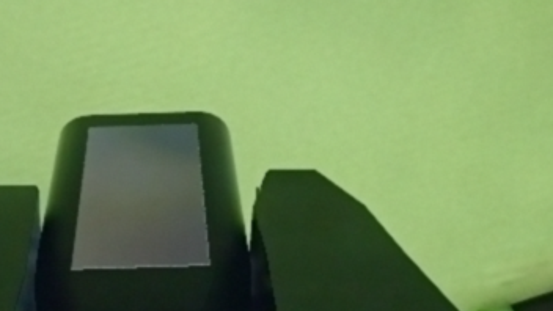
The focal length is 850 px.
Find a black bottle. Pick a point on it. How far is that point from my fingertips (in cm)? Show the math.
Where the fingertips would meet: pixel (145, 250), depth ≈ 9.7 cm
Black bottle: pixel (118, 305), depth ≈ 7.6 cm
Forward = object depth − fingertip depth = 7.6 − 9.7 = -2.1 cm
Right of the fingertips ≈ -0.2 cm
Down from the fingertips ≈ 0.3 cm
Straight-line distance = √(forward² + right² + down²) = √((-2.1)² + (-0.2)² + 0.3²) = 2.1 cm
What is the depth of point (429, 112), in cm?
17.0
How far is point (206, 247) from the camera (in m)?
0.08
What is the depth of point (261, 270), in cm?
7.7
